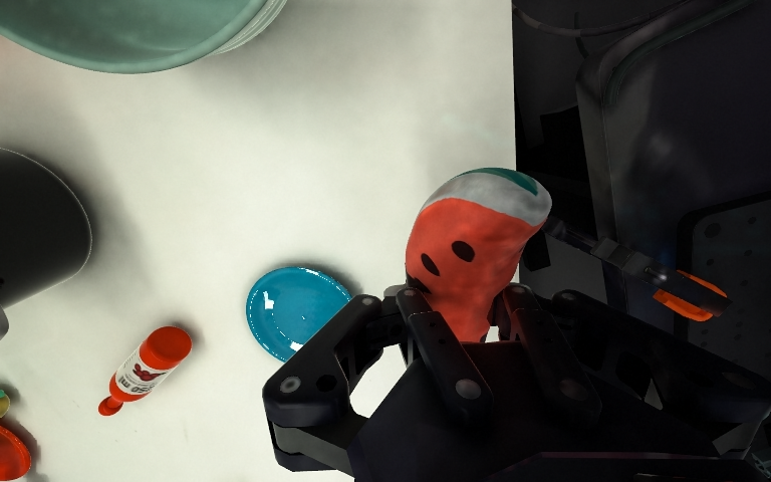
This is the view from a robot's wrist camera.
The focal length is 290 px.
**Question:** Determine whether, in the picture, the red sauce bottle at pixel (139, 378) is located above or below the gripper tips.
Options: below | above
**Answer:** below

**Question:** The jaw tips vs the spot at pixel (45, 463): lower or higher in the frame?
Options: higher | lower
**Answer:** higher

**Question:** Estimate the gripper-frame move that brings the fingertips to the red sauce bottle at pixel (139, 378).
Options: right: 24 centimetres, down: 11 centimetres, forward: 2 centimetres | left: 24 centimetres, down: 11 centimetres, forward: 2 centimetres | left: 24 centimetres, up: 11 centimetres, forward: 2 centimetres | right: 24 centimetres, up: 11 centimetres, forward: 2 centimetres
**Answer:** left: 24 centimetres, down: 11 centimetres, forward: 2 centimetres

